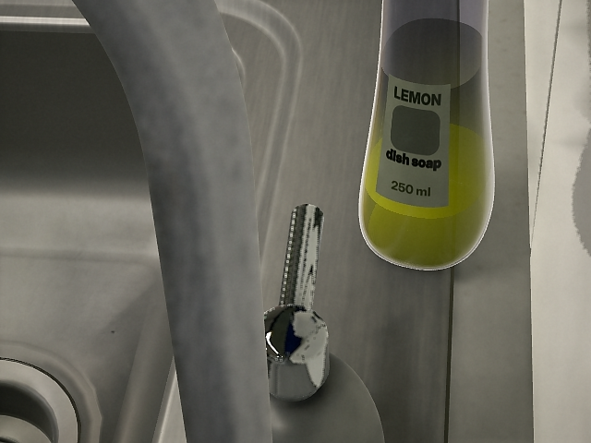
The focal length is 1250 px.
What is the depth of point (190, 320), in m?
0.219
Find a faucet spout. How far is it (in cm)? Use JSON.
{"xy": [220, 263], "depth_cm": 20.9}
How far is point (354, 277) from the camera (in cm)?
49.0
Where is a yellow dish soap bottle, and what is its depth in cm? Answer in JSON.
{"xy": [427, 134], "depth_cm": 44.5}
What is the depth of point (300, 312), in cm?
38.8
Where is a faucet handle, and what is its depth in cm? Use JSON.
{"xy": [298, 381], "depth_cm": 38.4}
